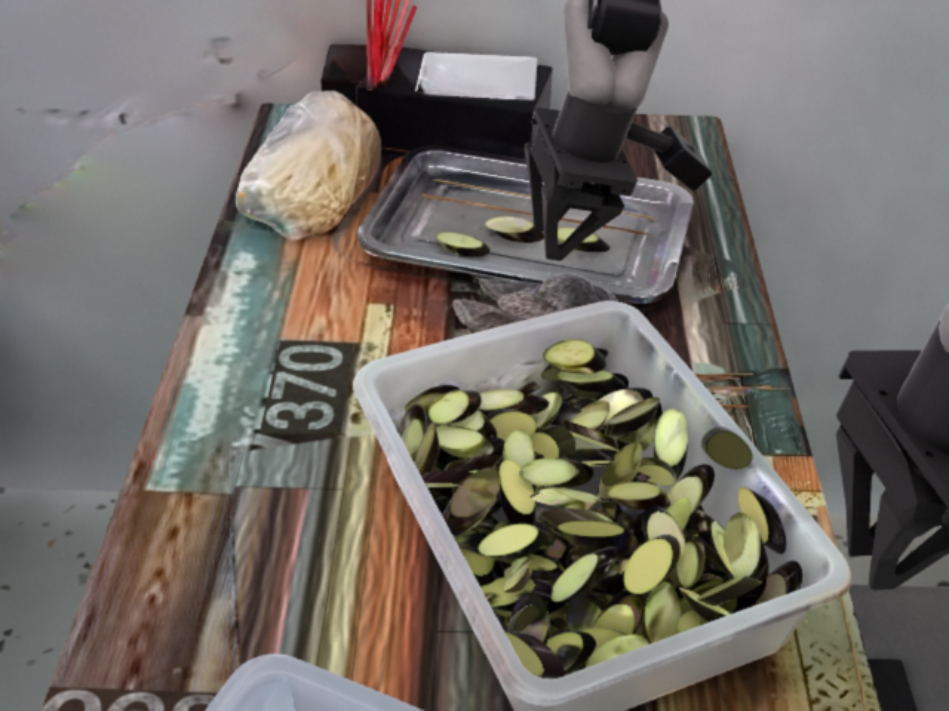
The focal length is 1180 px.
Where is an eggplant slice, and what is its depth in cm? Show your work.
Pixel: (648, 560)
Edges: (627, 588), (676, 539)
Size in the image = √((676 - 627)² + (588 - 539)²) = 69 px
True size ≈ 4.9 cm
Distance from the camera = focal length × true size / size in the image = 1180 × 4.9 / 69 = 83.8 cm
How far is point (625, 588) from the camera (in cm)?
79.8
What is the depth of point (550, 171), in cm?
94.5
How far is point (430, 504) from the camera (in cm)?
78.8
